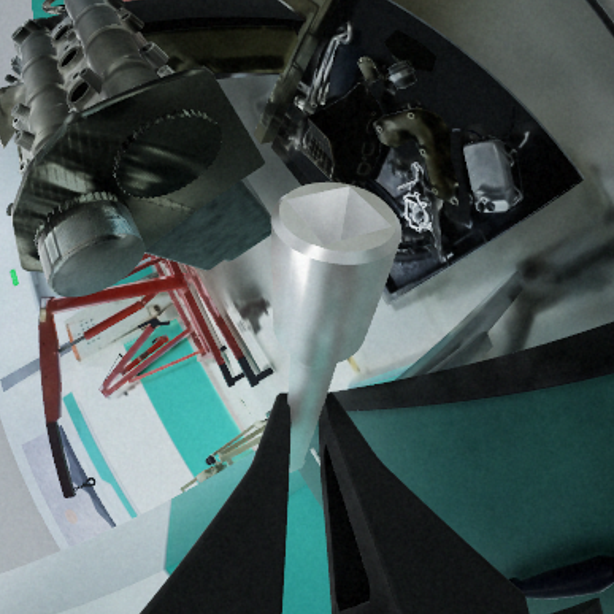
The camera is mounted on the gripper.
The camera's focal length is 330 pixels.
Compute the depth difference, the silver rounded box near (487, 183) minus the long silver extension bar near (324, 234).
about 51.2 cm

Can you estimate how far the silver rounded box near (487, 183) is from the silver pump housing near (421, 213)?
about 21.8 cm

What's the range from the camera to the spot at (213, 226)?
about 43.6 cm

